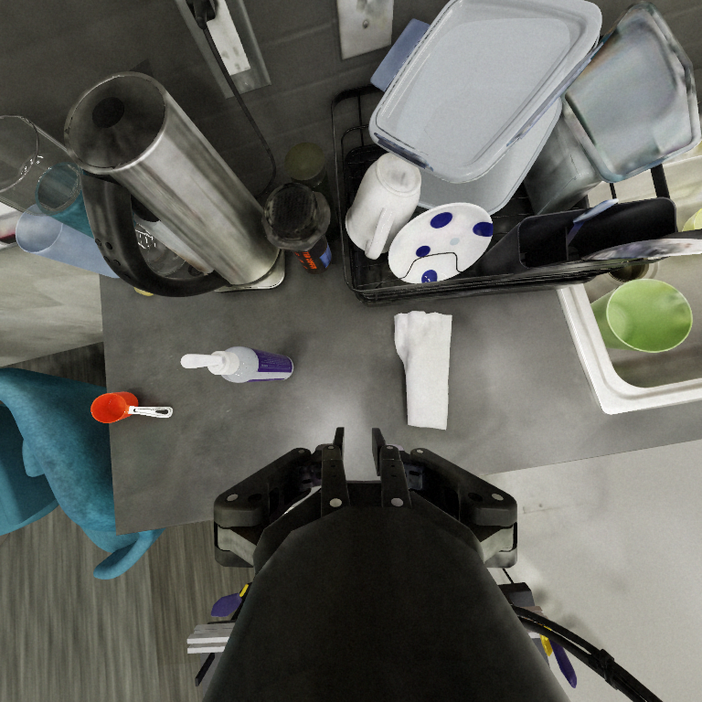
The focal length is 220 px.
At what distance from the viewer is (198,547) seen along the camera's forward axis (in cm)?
125.5

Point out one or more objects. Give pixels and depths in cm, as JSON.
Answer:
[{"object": "clear rectangular container", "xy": [634, 82], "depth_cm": 27.2}, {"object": "white folded towel", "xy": [425, 393], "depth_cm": 38.0}, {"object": "dark coffee maker", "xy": [303, 216], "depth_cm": 30.0}, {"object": "silver electric kettle", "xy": [136, 132], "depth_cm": 21.1}, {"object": "lid", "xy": [482, 79], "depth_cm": 23.1}]

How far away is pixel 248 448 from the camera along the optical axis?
1.350 feet

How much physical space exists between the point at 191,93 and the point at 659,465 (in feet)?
6.82

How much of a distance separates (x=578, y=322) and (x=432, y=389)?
10.51 inches

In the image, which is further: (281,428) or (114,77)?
(281,428)

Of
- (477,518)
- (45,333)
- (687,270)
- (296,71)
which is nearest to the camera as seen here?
(477,518)

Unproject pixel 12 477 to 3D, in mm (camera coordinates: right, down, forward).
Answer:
(-1285, 480, 844)

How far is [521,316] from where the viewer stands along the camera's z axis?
1.271 feet

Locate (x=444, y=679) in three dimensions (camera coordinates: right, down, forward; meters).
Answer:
(0.013, 0.044, 0.030)

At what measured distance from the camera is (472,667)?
0.103ft

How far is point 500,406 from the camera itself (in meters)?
0.38

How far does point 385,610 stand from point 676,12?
0.76 metres

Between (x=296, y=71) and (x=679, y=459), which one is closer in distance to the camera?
(x=296, y=71)

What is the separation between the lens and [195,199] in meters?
0.26

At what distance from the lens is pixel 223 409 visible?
0.42 metres

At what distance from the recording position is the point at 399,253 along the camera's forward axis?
1.092 ft
